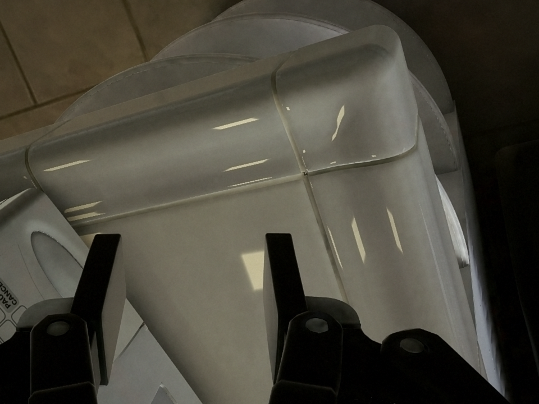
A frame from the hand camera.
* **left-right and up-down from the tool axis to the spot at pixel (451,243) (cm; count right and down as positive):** [14.2, 9.3]
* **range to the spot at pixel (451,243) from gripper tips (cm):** 23.7
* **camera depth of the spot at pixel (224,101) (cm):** 31.8
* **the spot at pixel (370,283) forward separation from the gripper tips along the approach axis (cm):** 13.0
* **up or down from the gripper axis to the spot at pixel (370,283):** down
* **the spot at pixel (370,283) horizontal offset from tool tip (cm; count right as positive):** 8.9
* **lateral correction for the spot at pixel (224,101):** right
